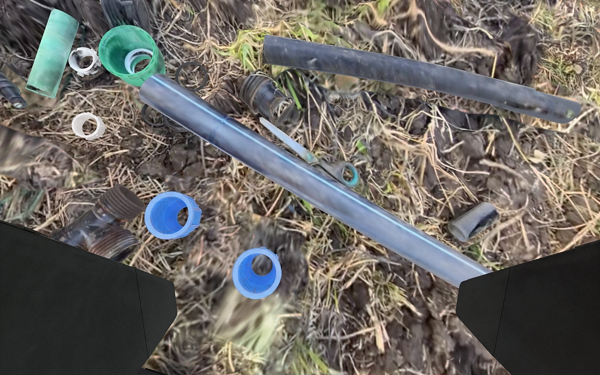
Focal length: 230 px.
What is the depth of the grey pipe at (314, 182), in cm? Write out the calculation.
Real size ~ 2.7 cm
Endpoints: (304, 200), (321, 171)
Apparent size = sqrt((321 - 304)**2 + (200 - 171)**2) = 34 px
Distance = focal length * real size / apparent size = 230 * 2.7 / 34 = 18.3 cm
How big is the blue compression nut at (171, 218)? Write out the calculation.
Real size ~ 5.3 cm
Endpoints: (169, 239), (176, 192)
Apparent size = sqrt((176 - 169)**2 + (239 - 192)**2) = 48 px
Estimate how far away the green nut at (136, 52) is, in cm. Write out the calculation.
Real size ~ 6.8 cm
Endpoints: (105, 68), (155, 43)
Apparent size = sqrt((155 - 105)**2 + (68 - 43)**2) = 56 px
Distance = focal length * real size / apparent size = 230 * 6.8 / 56 = 27.9 cm
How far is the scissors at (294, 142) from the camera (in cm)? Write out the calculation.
Real size ~ 16.4 cm
Endpoints: (259, 121), (360, 181)
Apparent size = sqrt((360 - 259)**2 + (181 - 121)**2) = 117 px
Distance = focal length * real size / apparent size = 230 * 16.4 / 117 = 32.2 cm
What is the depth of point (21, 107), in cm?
29.9
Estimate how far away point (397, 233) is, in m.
0.181
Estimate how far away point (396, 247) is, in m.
0.183
